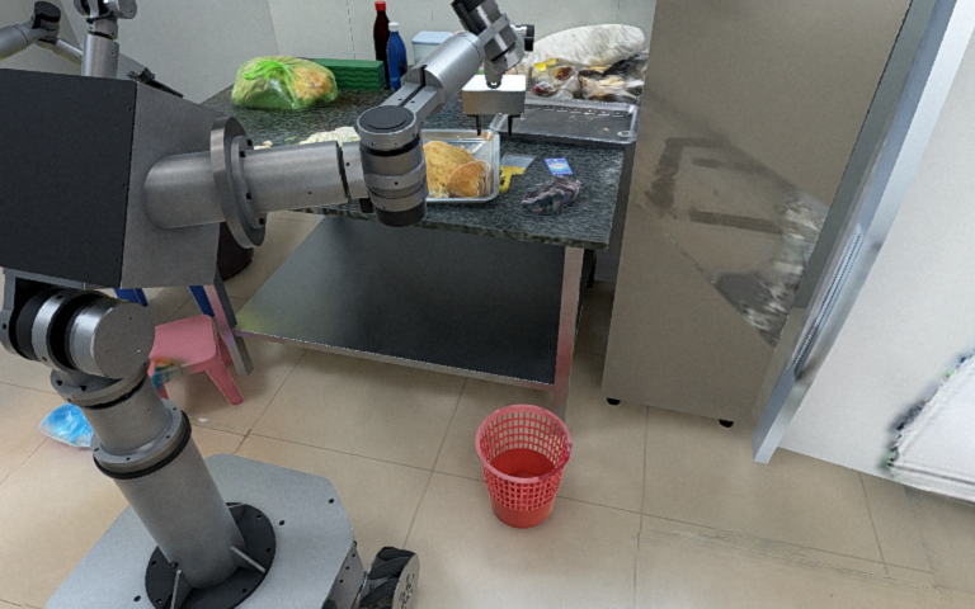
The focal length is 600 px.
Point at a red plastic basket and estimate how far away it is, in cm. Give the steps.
Position in the image: (522, 475)
Edges: (513, 404), (543, 521)
Span in pixels = sqrt((543 - 513)**2 + (521 - 404)**2) = 121 px
Physical span ~ 32.1 cm
Distance = focal length * physical span / span in pixels = 600 * 32.1 / 121 = 159.2 cm
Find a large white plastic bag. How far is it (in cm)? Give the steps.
Position in the image: (612, 45)
Edges: (583, 26), (588, 68)
Span in pixels = sqrt((588 - 583)**2 + (68 - 26)**2) = 42 px
Physical span ~ 13.4 cm
Distance = focal length * physical span / span in pixels = 600 * 13.4 / 42 = 191.4 cm
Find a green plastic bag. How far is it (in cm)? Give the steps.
Position in the image: (272, 78)
Edges: (236, 79), (336, 85)
Span in pixels = sqrt((336 - 236)**2 + (85 - 79)**2) = 100 px
Physical span ~ 28.5 cm
Distance = focal length * physical span / span in pixels = 600 * 28.5 / 100 = 171.0 cm
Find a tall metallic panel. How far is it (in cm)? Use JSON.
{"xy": [893, 169], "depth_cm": 118.1}
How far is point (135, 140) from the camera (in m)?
0.705
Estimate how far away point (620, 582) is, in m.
1.490
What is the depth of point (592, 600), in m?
1.457
